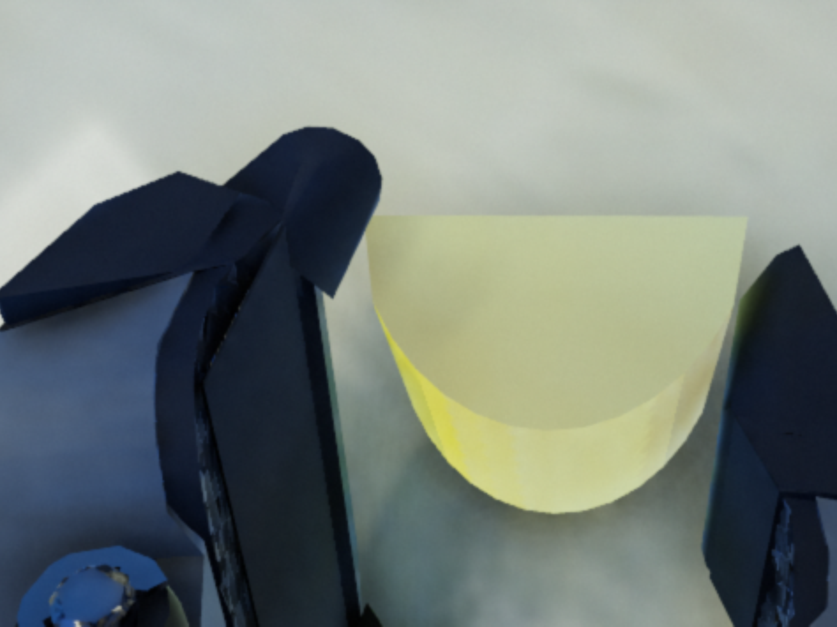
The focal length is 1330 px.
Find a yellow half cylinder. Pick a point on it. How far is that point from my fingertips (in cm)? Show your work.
Where the fingertips would meet: pixel (550, 312), depth ≈ 13.2 cm
Yellow half cylinder: pixel (588, 359), depth ≈ 11.3 cm
Forward = object depth - fingertip depth = 11.3 - 13.2 = -1.9 cm
Right of the fingertips ≈ 0.2 cm
Down from the fingertips ≈ 0.4 cm
Distance = √(forward² + right² + down²) = √((-1.9)² + 0.2² + 0.4²) = 2.0 cm
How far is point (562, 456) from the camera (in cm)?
11.9
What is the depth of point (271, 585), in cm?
10.7
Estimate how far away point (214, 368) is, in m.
0.089
